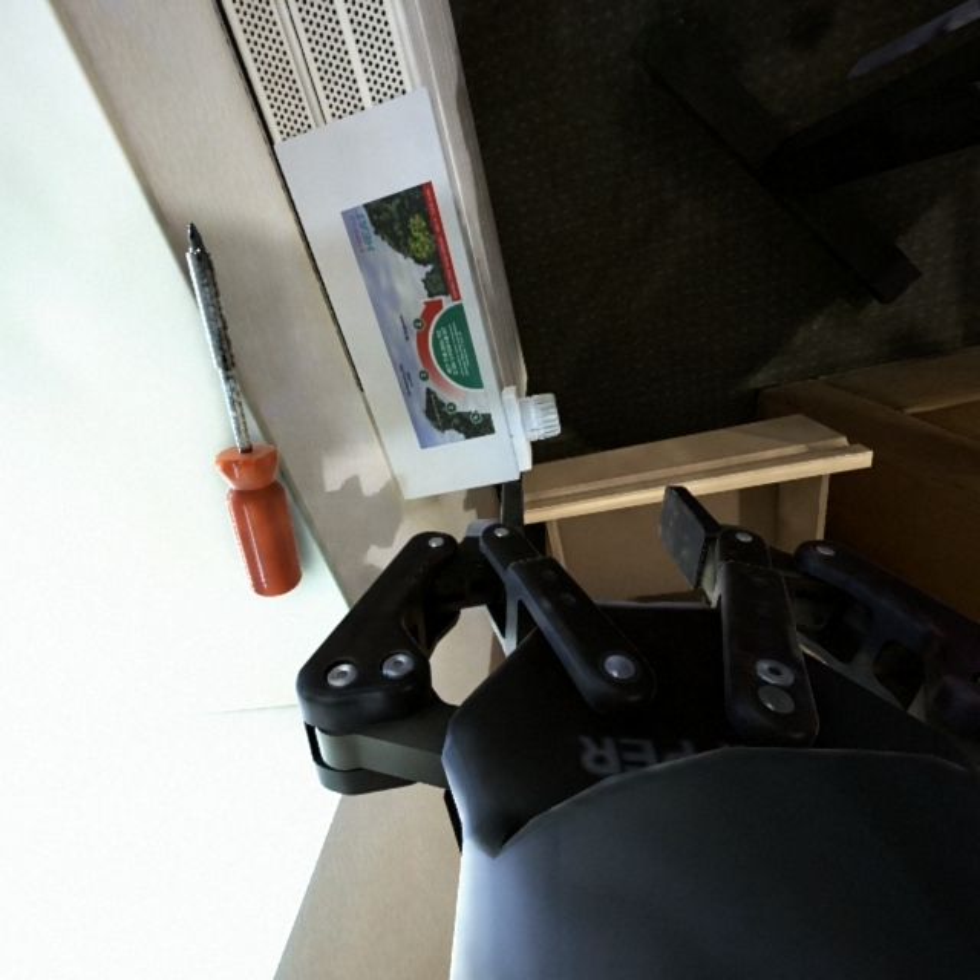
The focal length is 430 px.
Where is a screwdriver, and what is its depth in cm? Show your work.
Pixel: (251, 510)
Edge pixels: (189, 252), (283, 593)
Size in the image = sqrt((283 - 189)^2 + (593 - 252)^2) = 354 px
Physical size: about 17.3 cm
Distance = focal length * physical size / size in the image = 430 * 17.3 / 354 = 21.0 cm
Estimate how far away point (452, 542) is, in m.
0.119
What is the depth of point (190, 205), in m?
0.234
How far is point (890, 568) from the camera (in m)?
0.579
